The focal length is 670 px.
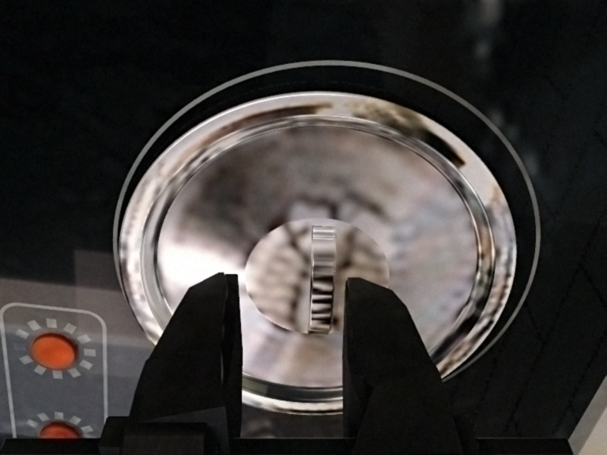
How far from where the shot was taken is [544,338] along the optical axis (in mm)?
185

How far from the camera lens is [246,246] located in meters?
0.165

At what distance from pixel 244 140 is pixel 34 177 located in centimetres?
5.1

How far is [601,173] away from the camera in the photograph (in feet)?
0.517

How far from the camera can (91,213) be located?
16.4 centimetres

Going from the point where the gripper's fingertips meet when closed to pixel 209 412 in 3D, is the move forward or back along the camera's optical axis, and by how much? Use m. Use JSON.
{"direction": "back", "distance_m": 0.045}

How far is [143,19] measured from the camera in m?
0.139

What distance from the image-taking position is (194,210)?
0.161m

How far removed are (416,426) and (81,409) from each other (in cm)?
12.7

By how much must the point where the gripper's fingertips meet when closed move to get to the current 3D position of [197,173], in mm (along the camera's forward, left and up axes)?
(4, 22, 33)

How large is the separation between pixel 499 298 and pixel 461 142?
0.154 feet

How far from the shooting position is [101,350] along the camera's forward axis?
0.617ft

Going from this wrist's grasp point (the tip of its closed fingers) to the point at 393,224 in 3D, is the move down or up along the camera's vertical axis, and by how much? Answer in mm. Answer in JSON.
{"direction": "up", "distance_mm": 21}

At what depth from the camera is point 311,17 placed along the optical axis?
138 millimetres

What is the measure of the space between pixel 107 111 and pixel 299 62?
0.146ft

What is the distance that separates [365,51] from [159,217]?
63 millimetres

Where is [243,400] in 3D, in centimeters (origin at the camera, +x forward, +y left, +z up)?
(19.3, 1.7, -5.0)

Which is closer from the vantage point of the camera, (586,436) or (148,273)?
(148,273)

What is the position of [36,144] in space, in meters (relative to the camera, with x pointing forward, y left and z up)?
(0.154, 0.061, 0.019)

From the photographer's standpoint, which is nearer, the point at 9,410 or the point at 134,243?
the point at 134,243

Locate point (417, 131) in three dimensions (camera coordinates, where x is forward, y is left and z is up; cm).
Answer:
(14.8, -2.5, 2.1)

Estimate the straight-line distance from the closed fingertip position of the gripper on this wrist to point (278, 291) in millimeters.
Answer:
20

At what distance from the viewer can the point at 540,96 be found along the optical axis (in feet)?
0.484

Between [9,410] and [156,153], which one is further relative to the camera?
[9,410]

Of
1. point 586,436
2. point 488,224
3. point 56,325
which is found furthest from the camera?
point 586,436

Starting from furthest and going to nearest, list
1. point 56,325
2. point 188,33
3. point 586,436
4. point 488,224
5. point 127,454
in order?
point 586,436, point 56,325, point 488,224, point 188,33, point 127,454

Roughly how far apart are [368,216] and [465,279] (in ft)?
0.109
